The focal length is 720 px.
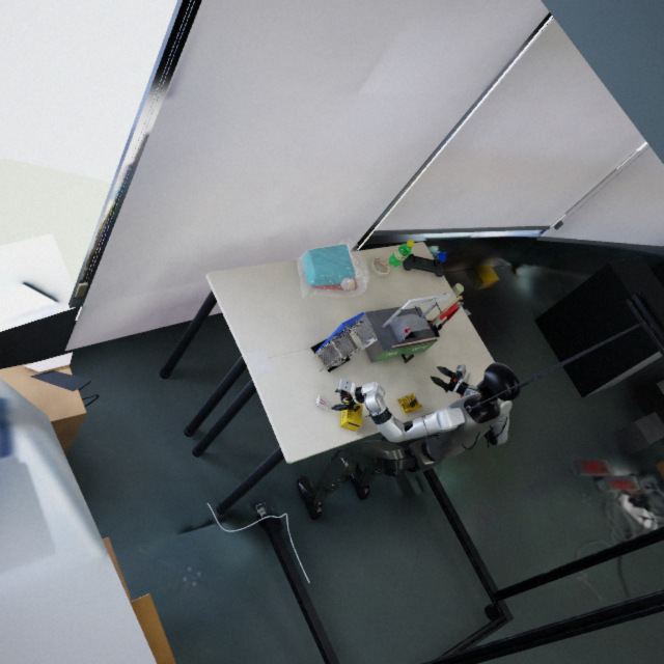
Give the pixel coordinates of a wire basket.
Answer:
[334, 353]

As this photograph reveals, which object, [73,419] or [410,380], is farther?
[410,380]

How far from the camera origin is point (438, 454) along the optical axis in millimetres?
2728

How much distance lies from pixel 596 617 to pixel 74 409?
178.0 cm

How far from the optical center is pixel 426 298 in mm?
2794

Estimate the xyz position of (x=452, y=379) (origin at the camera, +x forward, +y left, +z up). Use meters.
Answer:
(2.878, -0.482, -0.188)

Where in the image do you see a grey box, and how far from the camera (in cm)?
[404,324], 286.9 cm

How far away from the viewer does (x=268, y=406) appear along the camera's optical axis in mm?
2575

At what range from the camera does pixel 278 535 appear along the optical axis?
3034mm

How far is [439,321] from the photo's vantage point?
3.092 meters

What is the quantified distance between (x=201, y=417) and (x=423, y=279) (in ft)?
3.879

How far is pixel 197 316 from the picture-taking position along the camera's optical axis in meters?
2.932

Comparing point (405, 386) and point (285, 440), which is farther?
point (405, 386)

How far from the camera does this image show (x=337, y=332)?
268.1 cm

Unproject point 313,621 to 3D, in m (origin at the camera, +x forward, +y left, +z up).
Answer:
(2.912, 0.073, -1.170)

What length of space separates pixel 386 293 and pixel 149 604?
63.26 inches

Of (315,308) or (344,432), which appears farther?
(315,308)

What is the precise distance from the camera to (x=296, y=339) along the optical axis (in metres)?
2.794

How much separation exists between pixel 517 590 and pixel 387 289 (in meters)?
1.490
